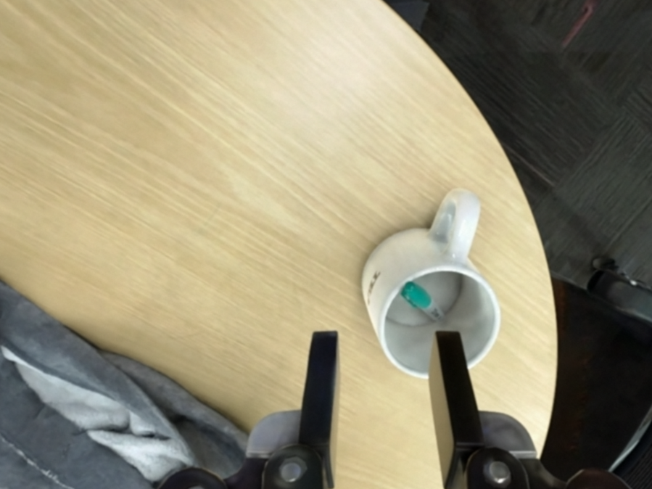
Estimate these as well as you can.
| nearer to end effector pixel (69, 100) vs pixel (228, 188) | pixel (228, 188) |
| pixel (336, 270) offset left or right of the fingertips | left: 3.3 cm |
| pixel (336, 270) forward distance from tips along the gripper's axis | 23.3 cm |
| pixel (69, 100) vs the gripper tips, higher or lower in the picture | higher |
